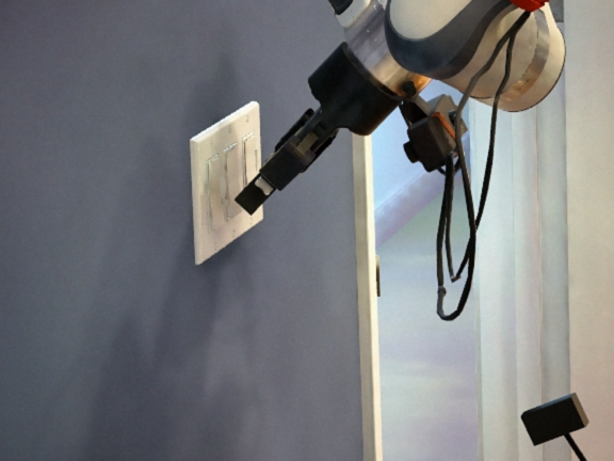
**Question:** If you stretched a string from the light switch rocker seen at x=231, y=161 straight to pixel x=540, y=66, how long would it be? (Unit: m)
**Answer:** About 0.33 metres

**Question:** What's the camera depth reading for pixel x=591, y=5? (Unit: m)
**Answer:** About 3.94 metres

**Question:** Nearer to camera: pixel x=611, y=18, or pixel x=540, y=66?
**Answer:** Pixel x=540, y=66

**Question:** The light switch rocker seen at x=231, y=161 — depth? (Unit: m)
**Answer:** About 2.84 metres

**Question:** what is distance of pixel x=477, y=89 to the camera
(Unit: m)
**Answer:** About 2.65 metres

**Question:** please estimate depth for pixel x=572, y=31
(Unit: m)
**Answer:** About 3.95 metres

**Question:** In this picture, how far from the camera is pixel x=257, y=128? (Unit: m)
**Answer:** About 2.90 metres

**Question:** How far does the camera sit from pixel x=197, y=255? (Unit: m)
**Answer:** About 2.78 metres

